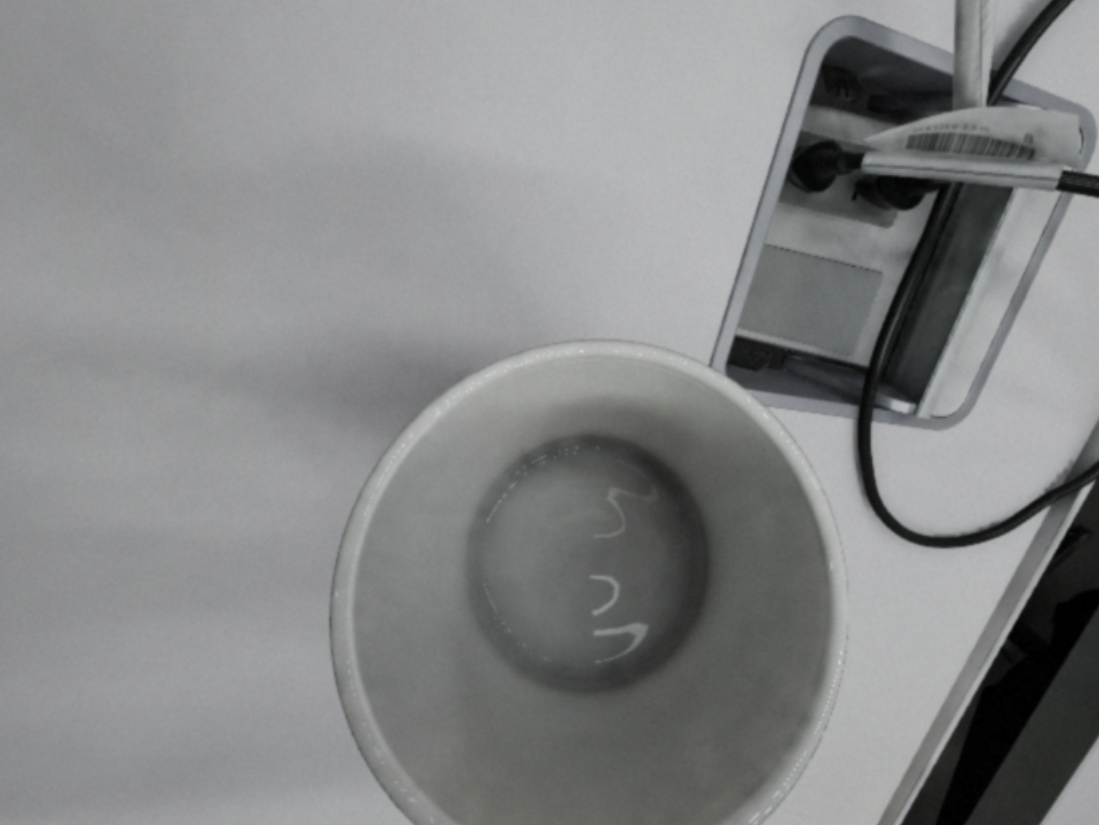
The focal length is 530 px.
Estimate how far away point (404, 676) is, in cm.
9.6
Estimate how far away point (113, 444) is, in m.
0.20
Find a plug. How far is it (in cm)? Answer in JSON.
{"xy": [810, 176], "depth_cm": 24.7}
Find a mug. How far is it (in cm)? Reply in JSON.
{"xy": [630, 676], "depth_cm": 15.7}
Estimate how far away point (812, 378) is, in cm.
29.1
